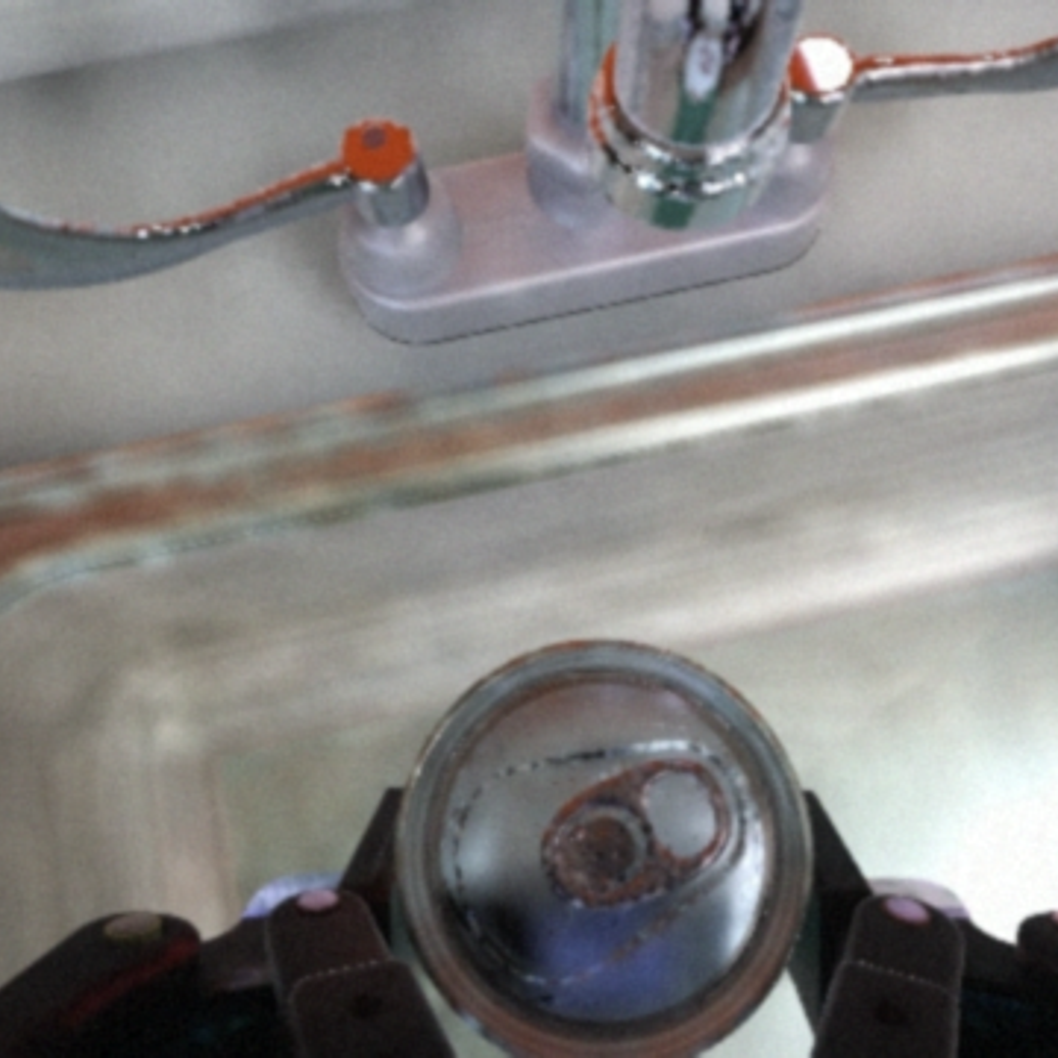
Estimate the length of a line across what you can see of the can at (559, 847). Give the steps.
Actual span ≈ 5.4 cm
Edges: (394, 847), (814, 847)
Apparent span = 814 − 394 = 420 px
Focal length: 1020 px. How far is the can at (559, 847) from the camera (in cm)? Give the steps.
Distance = focal length × actual span / apparent span = 1020 × 5.4 / 420 = 13.1 cm
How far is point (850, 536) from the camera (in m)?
0.380
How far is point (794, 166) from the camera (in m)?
0.259
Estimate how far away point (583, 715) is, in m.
0.136
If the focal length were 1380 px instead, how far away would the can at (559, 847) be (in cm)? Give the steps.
Distance = focal length × actual span / apparent span = 1380 × 5.4 / 420 = 17.7 cm
